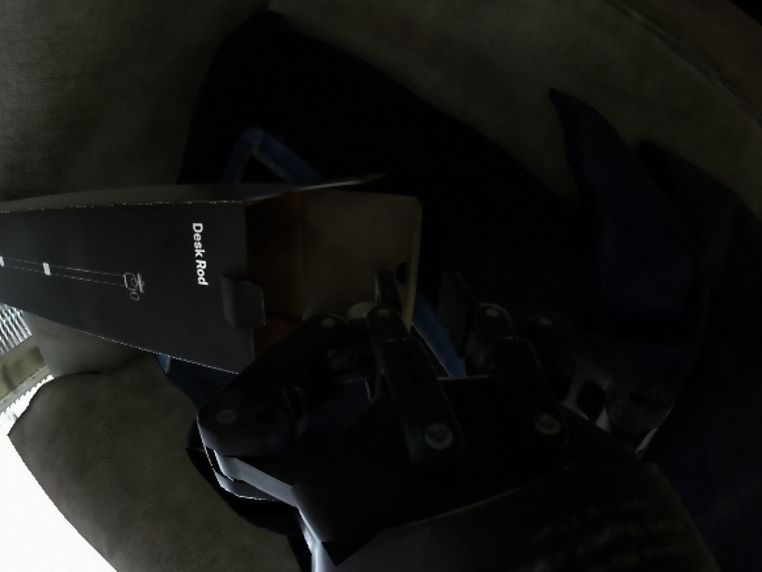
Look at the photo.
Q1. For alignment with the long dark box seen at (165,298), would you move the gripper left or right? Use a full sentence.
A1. The long dark box seen at (165,298) is positioned to the gripper's left.

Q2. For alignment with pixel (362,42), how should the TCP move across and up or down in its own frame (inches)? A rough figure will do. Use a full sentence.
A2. In the wrist camera view, aligning the jaws with pixel (362,42) takes a move of 1 inch left and 6 inches up.

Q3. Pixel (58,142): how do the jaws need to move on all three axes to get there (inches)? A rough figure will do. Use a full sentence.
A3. The three-part move needed to put the fingertips on pixel (58,142) is 12 inches left, 3 inches up and 6 inches forward.

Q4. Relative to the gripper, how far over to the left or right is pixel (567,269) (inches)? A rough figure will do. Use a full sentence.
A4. Compared with the fingertips, pixel (567,269) sits off to the side by 4 inches right.

